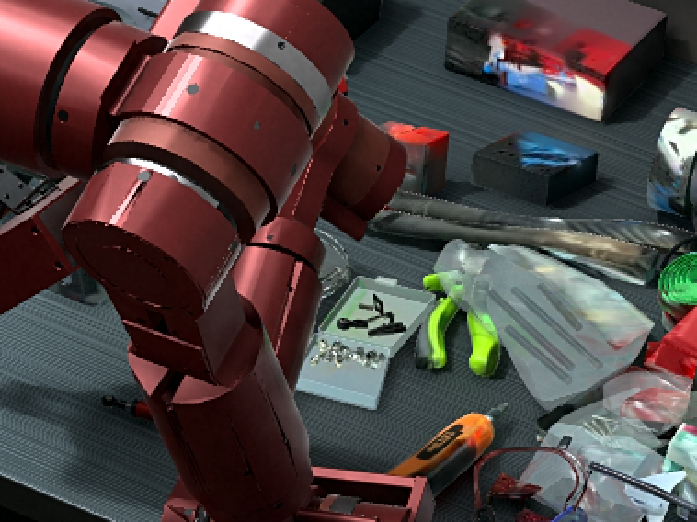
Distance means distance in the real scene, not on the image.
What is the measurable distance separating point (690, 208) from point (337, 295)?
0.878ft

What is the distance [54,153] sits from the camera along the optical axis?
236.1 centimetres

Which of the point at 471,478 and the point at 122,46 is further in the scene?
the point at 471,478

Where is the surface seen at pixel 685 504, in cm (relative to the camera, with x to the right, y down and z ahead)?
(20.7, 15.0, 284.3)

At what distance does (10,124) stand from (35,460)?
602mm

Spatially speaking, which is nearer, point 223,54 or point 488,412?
point 223,54

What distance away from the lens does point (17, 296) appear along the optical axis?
281.7cm

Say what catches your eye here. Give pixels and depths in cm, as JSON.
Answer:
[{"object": "carton", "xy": [510, 32], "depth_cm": 331.0}, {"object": "tape roll", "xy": [688, 129], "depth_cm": 317.0}, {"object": "translucent plastic bags", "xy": [543, 326], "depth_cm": 303.1}]

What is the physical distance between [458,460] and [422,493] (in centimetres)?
32.4

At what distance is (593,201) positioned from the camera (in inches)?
126.68

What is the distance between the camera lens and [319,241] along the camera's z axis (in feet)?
8.911

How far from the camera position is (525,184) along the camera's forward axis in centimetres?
319.9

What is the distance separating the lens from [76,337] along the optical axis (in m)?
3.039

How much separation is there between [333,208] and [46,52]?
1.465ft

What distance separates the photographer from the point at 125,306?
2.371 metres

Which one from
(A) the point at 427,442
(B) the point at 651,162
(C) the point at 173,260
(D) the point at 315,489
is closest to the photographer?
(C) the point at 173,260

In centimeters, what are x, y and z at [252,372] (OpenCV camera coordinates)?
(-5.0, 5.8, 240.3)

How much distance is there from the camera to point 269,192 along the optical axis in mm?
2329
